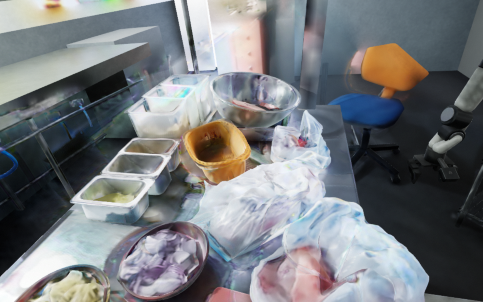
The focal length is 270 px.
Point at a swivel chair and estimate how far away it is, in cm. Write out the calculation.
Position in the image: (370, 110)
Endpoints: (359, 160), (390, 43)
Apparent span = sqrt((390 - 359)^2 + (160 - 43)^2) = 121 px
Actual span: about 80.5 cm
Depth = focal length * actual span / apparent span = 270 * 80.5 / 121 = 179.6 cm
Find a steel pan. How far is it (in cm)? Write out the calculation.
Position in the image: (137, 186)
Endpoints: (74, 195), (148, 202)
Apparent span = sqrt((148 - 74)^2 + (202 - 195)^2) = 74 px
Actual span: about 17.3 cm
Depth = focal length * actual span / apparent span = 270 * 17.3 / 74 = 63.1 cm
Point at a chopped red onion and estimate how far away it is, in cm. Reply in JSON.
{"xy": [166, 256], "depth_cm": 51.2}
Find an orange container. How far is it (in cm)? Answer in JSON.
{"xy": [217, 153], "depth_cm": 85.5}
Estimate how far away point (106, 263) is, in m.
0.56
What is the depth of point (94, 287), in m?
0.47
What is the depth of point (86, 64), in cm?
165.2
